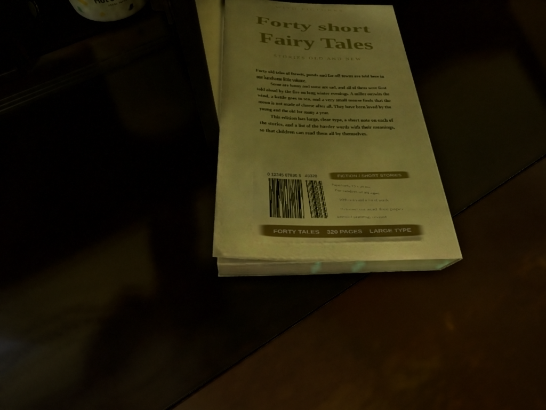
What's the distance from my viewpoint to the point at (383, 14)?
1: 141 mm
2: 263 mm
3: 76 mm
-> 2
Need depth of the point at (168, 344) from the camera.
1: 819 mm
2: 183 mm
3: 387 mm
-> 2
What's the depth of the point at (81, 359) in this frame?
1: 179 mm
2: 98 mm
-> 1
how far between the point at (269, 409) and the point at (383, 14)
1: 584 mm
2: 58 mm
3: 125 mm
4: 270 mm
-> 4
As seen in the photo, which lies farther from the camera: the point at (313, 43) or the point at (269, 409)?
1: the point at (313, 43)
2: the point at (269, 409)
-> 1
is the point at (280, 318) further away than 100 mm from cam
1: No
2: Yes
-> 2
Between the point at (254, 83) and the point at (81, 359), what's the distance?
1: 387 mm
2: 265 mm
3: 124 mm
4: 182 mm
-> 4
